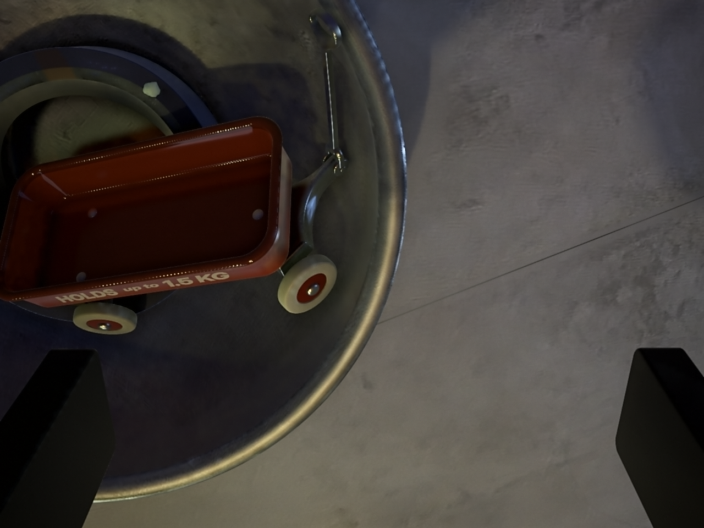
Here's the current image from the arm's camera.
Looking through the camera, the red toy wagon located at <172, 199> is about 23.0 cm away.
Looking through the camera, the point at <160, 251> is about 22.3 cm away.
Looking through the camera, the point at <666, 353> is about 10.5 cm away.
